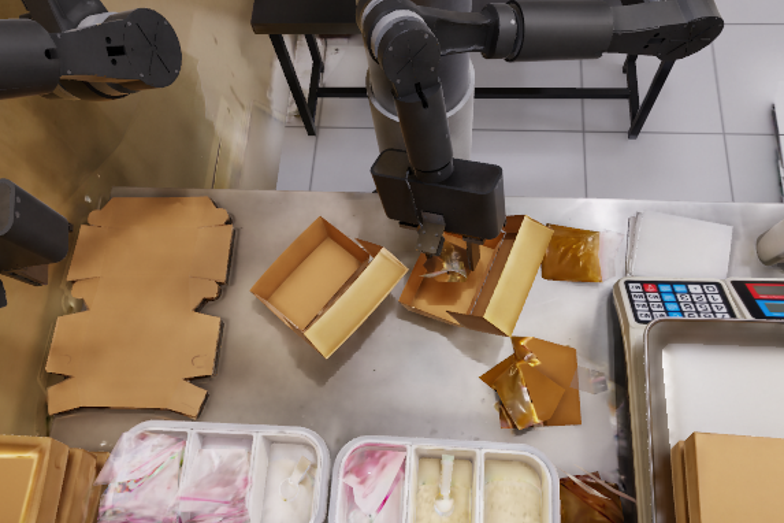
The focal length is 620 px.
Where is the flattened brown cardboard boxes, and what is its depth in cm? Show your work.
Pixel: (151, 352)
Endpoints: (125, 406), (153, 197)
Span in pixels = sqrt((153 - 125)^2 + (406 - 197)^2) = 211 px
Real span: about 30.1 cm
Distance = focal length * real span / span in pixels = 620 * 30.1 / 211 = 88.4 cm
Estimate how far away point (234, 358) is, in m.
0.841
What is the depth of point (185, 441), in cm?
74.7
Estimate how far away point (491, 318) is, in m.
0.696
